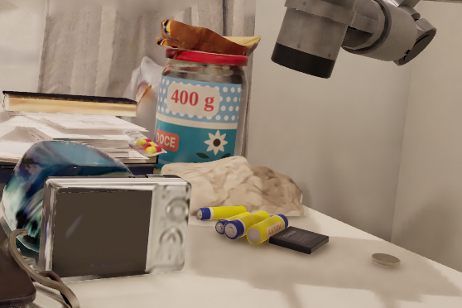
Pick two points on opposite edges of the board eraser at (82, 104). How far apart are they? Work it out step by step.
Physical size ≈ 14.2 cm
Edge pixels: (1, 100), (137, 108)
Size in pixels = √((137 − 1)² + (108 − 100)²) = 136 px
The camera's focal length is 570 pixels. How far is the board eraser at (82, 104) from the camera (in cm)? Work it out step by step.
Depth = focal length × physical size / size in pixels = 570 × 14.2 / 136 = 59.5 cm
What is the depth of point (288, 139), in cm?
98.9
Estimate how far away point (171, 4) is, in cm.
74.1
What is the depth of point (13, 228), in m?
0.374
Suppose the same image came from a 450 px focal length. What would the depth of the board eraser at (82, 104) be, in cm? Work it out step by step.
Depth = focal length × physical size / size in pixels = 450 × 14.2 / 136 = 47.0 cm
